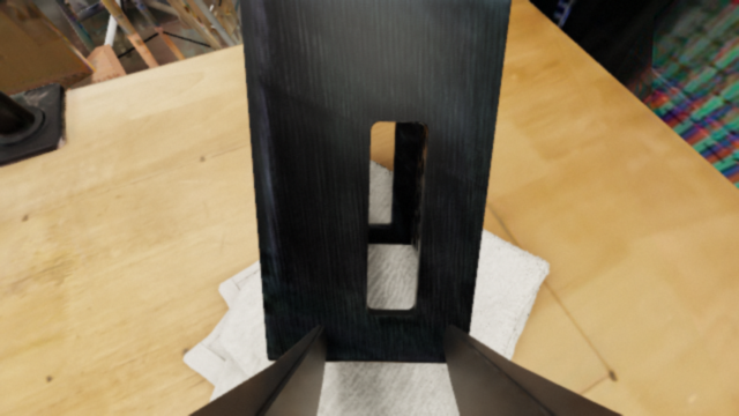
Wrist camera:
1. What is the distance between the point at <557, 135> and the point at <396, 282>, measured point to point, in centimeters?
22.7 centimeters
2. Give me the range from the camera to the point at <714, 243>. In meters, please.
0.257 meters
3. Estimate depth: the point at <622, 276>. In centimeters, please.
24.4 centimeters
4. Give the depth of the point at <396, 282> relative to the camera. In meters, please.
0.231 meters
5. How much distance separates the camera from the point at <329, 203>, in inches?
4.0 inches
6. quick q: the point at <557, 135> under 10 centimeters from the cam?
no
